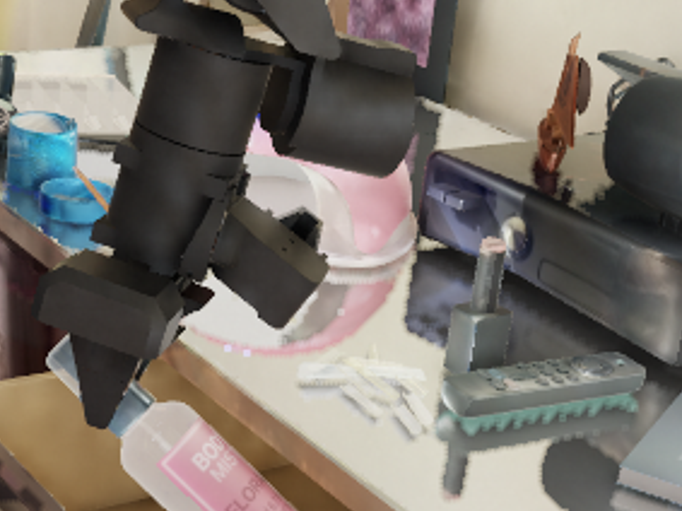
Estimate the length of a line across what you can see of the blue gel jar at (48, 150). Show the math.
Real size: about 5.5 cm
Edge pixels: (7, 150), (76, 150)
Apparent size = 76 - 7 = 69 px
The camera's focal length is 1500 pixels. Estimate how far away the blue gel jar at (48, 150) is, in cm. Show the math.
Depth = focal length * real size / apparent size = 1500 * 5.5 / 69 = 119.6 cm
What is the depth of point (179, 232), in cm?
72.5
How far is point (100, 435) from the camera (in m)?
1.113
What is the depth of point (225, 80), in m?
0.700
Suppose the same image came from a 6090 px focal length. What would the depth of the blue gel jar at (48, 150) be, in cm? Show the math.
Depth = focal length * real size / apparent size = 6090 * 5.5 / 69 = 485.4 cm
